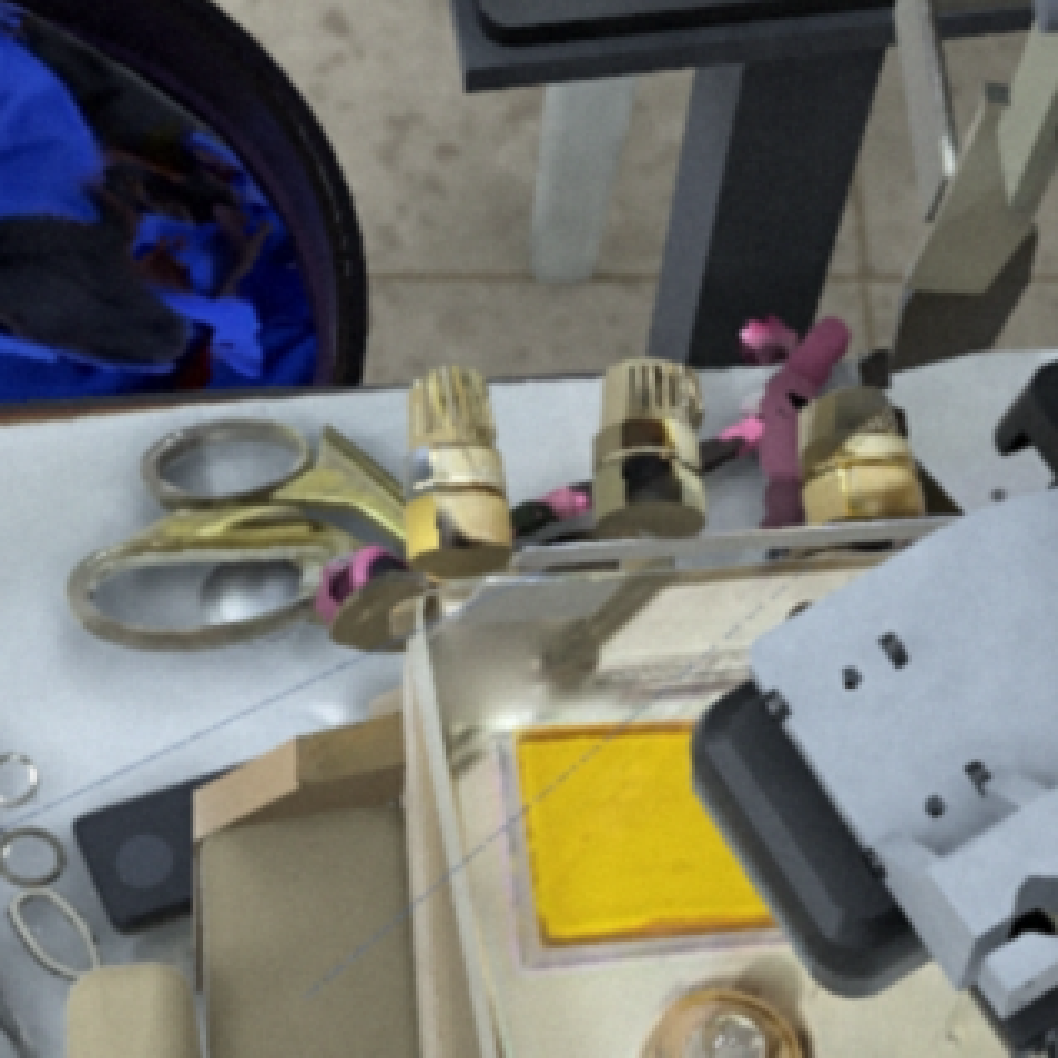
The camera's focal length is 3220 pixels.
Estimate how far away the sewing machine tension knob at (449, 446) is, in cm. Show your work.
True span ≈ 3.7 cm
Endpoints: (442, 374), (462, 578)
Apparent span = √((462 − 442)² + (578 − 374)²) = 205 px
Depth = focal length × true span / apparent span = 3220 × 3.7 / 205 = 58.1 cm
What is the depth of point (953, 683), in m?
0.412
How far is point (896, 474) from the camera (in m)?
0.587
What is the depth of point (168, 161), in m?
1.279
